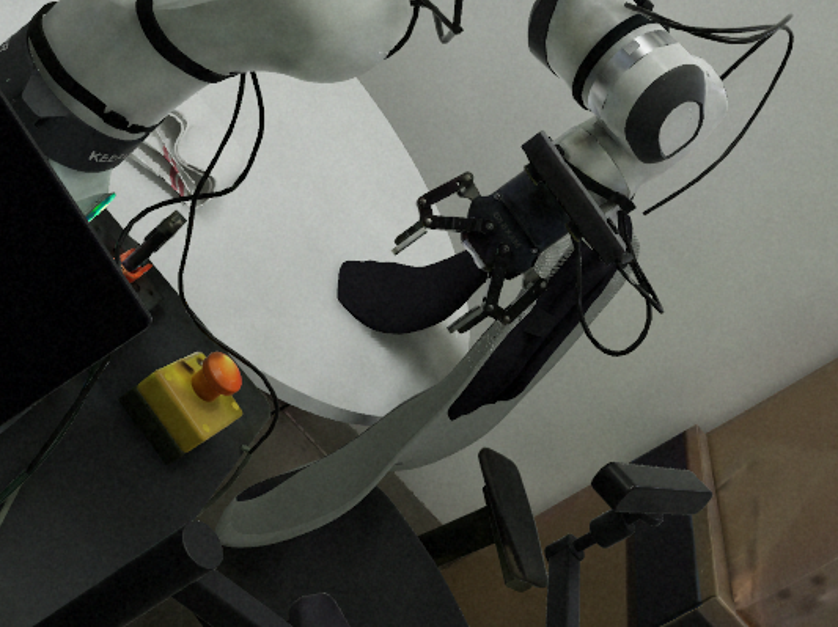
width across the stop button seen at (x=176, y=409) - 7.0 cm.
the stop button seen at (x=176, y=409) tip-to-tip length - 9.9 cm.
